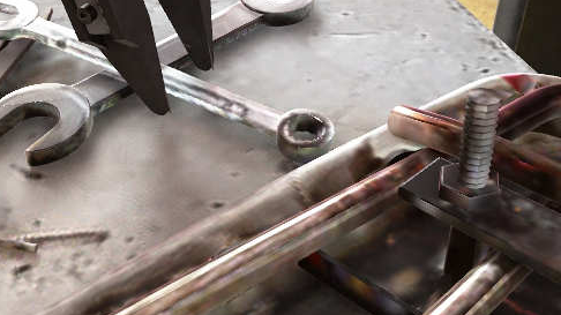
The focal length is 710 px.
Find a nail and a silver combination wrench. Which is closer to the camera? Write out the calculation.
Nail: at (34, 247), depth ≈ 19.4 cm
Silver combination wrench: at (176, 85), depth ≈ 23.7 cm
Comparison: 19.4 < 23.7
Closer: nail
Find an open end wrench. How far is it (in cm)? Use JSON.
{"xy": [54, 97], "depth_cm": 23.8}
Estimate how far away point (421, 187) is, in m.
0.13
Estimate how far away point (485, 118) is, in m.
0.12
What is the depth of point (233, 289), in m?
0.12
